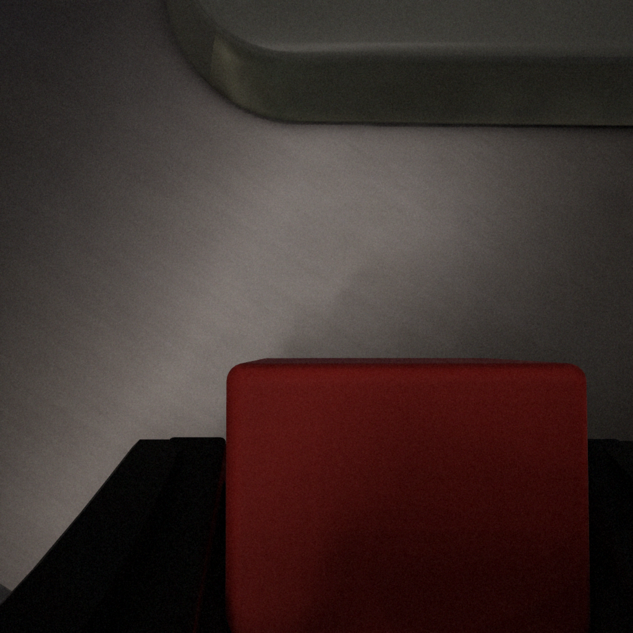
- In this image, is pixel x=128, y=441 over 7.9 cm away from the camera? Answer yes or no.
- Yes
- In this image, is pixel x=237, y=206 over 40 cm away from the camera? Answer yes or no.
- No
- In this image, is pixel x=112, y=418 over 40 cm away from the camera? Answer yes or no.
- No
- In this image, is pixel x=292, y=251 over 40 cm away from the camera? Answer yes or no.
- No
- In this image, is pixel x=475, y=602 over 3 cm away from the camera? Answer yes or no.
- Yes
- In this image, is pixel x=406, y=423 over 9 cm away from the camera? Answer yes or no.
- No
